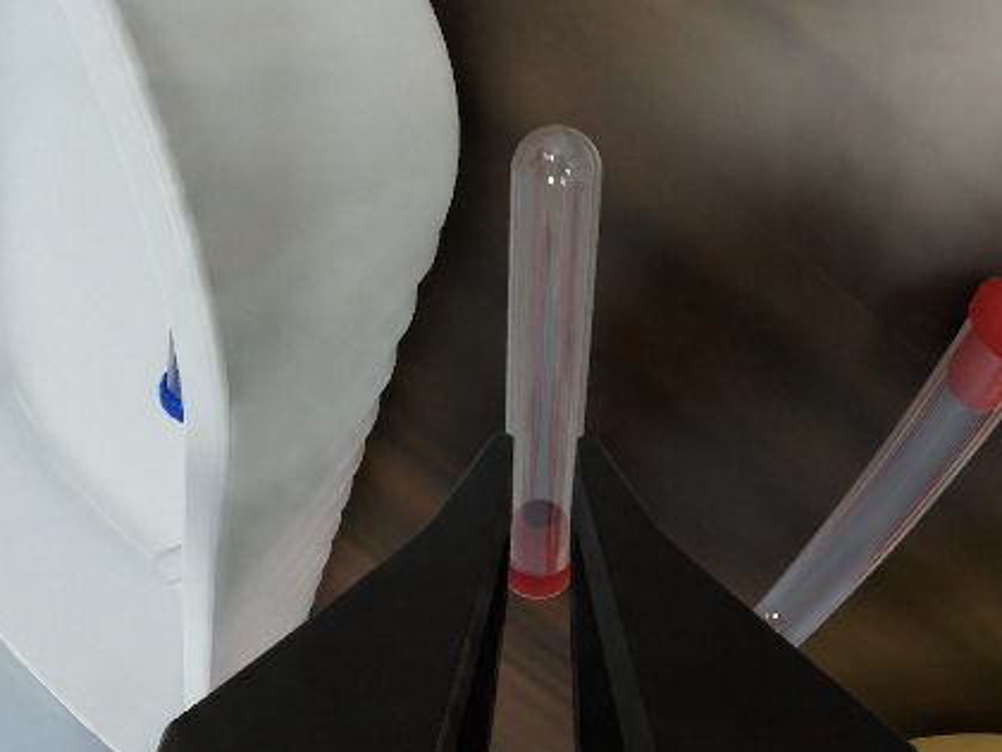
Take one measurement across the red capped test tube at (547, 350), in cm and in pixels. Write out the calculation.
Real size ≈ 1.1 cm
Edges: (508, 349), (588, 352)
Apparent size = √((588 - 508)² + (352 - 349)²) = 80 px
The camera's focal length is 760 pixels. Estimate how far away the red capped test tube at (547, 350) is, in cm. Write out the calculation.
Distance from the camera = focal length · real size / apparent size = 760 · 1.1 / 80 = 10.5 cm
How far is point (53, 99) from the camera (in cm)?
15.3
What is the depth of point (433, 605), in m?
0.064
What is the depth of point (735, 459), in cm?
11.9
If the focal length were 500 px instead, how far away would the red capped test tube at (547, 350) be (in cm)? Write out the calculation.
Distance from the camera = focal length · real size / apparent size = 500 · 1.1 / 80 = 6.9 cm
